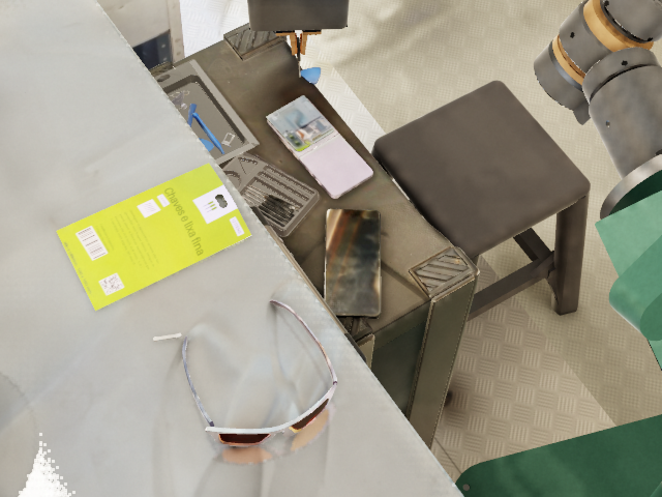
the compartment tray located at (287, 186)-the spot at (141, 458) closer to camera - The spot at (141, 458).
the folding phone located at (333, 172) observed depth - 167 cm.
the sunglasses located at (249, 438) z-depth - 121 cm.
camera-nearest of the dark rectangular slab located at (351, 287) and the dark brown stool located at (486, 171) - The dark rectangular slab.
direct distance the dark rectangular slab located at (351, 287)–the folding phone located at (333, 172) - 19 cm.
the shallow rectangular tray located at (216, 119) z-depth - 172 cm.
